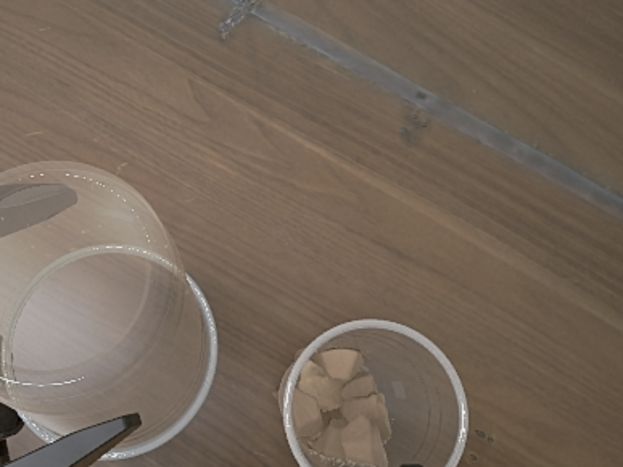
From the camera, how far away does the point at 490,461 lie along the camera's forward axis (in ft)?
1.450

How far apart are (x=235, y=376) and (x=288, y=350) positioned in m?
0.043

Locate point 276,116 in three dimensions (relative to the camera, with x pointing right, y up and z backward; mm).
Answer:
(-31, 91, -464)

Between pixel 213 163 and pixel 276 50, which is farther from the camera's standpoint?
pixel 276 50

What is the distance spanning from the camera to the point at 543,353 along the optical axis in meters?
0.468

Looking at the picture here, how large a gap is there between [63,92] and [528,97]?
37.0 centimetres

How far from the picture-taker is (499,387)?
0.456 m

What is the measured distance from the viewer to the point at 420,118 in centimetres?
48.9

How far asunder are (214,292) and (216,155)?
0.350 feet

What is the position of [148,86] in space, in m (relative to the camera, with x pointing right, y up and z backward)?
(-0.129, 0.117, -0.446)

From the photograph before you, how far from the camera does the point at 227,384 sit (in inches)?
16.19

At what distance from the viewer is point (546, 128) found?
1.673 ft

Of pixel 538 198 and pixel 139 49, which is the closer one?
pixel 139 49

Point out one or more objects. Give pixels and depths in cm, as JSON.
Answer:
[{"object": "empty clear plastic cup", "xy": [49, 239], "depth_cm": 13.4}]

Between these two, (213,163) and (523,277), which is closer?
(213,163)

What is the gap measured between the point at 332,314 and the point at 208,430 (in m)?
0.124

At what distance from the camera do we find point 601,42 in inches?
21.15

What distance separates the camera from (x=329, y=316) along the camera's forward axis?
43.9 cm
